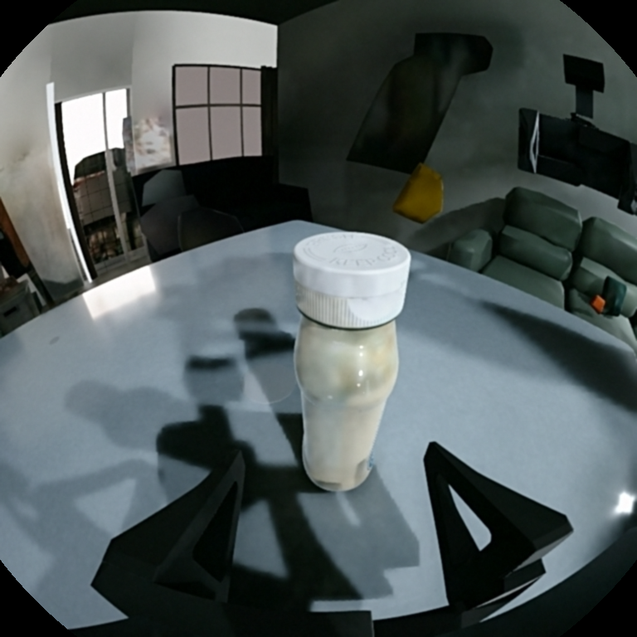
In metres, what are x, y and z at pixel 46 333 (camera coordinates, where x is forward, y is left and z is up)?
(0.273, 0.416, -0.023)

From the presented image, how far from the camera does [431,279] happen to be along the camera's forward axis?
38.6 cm

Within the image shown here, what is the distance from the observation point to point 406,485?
0.144 meters

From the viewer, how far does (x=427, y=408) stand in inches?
7.69

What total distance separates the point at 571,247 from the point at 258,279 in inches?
75.53

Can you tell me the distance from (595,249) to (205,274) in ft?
6.585

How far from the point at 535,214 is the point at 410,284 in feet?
5.368

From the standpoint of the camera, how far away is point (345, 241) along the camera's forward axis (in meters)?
0.097

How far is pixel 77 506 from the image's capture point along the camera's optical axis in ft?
0.351

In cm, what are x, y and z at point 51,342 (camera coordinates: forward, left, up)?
(25.6, 37.6, -3.4)

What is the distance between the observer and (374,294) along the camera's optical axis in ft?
0.260

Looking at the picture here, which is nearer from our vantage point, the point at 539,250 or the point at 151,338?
the point at 151,338

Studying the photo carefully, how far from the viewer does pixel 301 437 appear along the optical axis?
0.586 ft

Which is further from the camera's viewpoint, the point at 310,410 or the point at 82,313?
the point at 82,313

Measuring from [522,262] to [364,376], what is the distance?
1.901 metres

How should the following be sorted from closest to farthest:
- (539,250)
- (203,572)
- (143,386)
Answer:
(203,572) → (143,386) → (539,250)

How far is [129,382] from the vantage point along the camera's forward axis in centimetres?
21.3

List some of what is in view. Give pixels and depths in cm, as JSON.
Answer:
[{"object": "bottle", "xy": [352, 378], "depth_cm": 9.0}]
